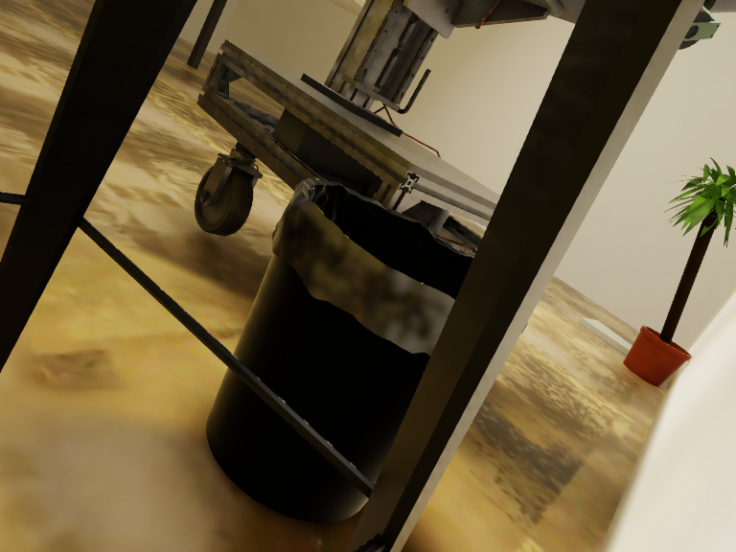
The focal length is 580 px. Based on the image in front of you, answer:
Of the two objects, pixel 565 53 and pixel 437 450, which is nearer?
pixel 565 53

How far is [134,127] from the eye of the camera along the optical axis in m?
1.687

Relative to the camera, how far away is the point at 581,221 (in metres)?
0.277

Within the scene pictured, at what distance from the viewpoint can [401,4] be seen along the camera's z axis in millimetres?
1107

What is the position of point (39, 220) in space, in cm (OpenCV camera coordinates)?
(-27.2, -4.6, 48.1)

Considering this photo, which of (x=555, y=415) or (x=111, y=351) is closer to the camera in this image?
(x=111, y=351)

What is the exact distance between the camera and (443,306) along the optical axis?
1.675 ft

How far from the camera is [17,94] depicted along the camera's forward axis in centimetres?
140.8

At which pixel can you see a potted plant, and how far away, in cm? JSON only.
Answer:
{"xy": [705, 201], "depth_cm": 186.7}

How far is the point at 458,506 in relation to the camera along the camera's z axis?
81.5 centimetres

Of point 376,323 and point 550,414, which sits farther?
point 550,414

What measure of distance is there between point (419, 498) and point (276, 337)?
11.81 inches

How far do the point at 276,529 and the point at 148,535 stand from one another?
136 mm

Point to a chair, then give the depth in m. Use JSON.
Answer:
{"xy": [95, 98], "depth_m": 0.439}

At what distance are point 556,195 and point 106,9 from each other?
346 millimetres

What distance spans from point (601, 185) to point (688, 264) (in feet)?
6.767

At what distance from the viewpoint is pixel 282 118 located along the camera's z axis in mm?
1014

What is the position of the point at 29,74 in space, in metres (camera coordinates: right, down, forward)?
(-0.942, -0.561, 1.613)

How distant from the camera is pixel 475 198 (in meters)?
0.887
